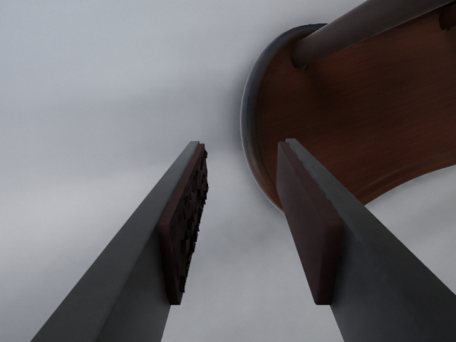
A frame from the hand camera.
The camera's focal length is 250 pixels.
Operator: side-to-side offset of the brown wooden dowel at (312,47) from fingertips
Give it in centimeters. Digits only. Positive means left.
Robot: -4
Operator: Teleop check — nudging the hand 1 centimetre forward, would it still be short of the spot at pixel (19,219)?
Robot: Yep.
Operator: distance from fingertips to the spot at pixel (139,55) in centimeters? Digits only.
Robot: 10
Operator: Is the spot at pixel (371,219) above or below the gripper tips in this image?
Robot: Below.
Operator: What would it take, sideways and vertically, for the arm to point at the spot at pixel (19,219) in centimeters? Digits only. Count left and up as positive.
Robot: +12, -4
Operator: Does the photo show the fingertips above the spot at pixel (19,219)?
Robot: Yep.
